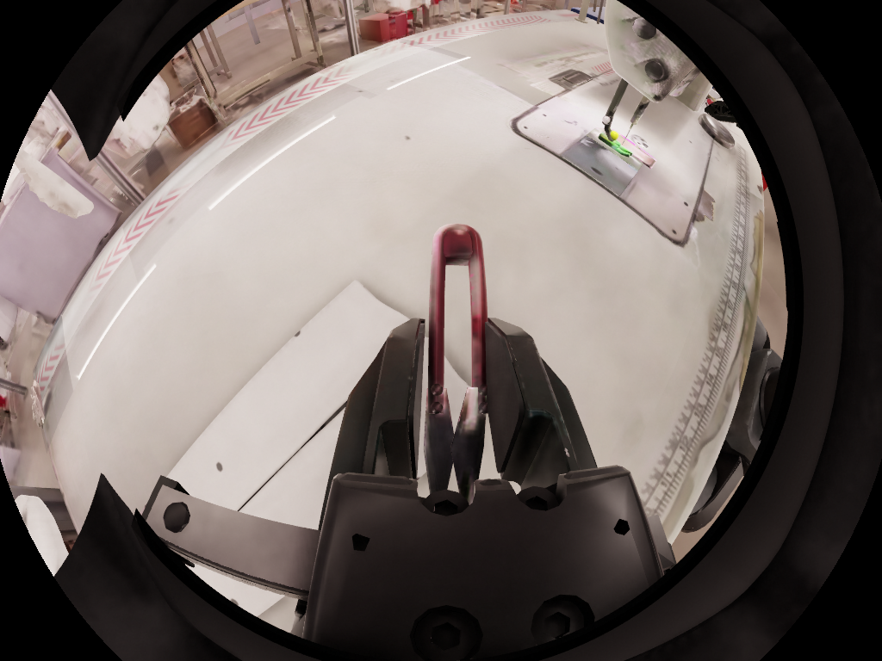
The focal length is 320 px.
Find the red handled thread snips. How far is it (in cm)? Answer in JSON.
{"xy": [468, 436], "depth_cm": 9.3}
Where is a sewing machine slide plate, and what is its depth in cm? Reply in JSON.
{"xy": [599, 162], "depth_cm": 21.8}
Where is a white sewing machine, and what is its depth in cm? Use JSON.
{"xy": [608, 103], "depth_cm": 26.0}
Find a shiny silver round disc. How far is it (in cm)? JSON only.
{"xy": [711, 125], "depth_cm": 25.9}
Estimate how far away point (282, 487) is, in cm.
12.9
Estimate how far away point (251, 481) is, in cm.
12.8
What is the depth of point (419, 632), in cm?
1.8
